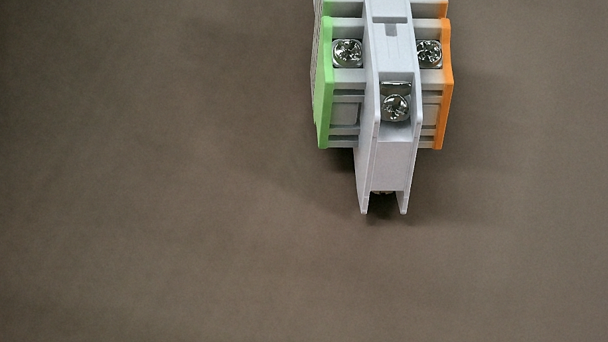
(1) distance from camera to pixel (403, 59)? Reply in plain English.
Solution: 12.7 in.
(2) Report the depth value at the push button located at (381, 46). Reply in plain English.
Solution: The camera is 12.8 in from the push button located at (381, 46).
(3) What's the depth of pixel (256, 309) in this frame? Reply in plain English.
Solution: Close to 12.9 in.
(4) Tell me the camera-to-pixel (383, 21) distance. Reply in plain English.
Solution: About 13.1 in from the camera.
